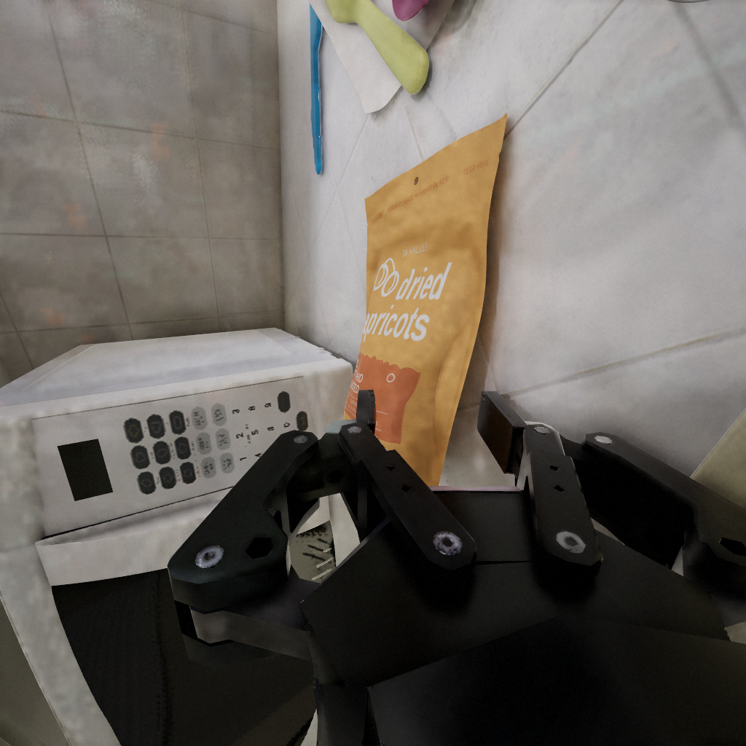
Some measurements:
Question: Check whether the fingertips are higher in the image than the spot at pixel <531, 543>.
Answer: Yes.

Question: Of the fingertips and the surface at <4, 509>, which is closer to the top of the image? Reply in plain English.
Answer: The fingertips are closer to the top edge than the surface at <4, 509>.

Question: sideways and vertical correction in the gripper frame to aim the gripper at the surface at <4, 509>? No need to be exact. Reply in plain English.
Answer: To center the surface at <4, 509> on the tool axis, the gripper moves 23cm to the left and 7cm down.

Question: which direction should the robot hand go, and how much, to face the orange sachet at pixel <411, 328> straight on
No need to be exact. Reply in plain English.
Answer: Along its own axes, the gripper should go toward the orange sachet at pixel <411, 328> by 0cm to the left and 3cm up.

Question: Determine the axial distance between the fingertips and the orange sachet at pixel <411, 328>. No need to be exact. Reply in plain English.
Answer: The approach depth from the fingertips to the orange sachet at pixel <411, 328> is about 3cm.

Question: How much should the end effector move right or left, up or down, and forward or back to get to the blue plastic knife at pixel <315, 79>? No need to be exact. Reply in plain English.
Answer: The fingertips will meet the blue plastic knife at pixel <315, 79> after a gripper-frame move of 7cm to the left, 21cm up and 22cm forward.

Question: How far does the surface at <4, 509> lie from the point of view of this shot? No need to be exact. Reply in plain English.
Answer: The distance between the camera and the surface at <4, 509> comes out to 20cm.

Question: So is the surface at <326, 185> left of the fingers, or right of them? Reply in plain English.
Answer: With the gripper as reference, the surface at <326, 185> sits to the left.

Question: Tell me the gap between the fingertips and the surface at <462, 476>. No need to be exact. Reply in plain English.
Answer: Measured at the fingertips, my distance to the surface at <462, 476> is 7cm.

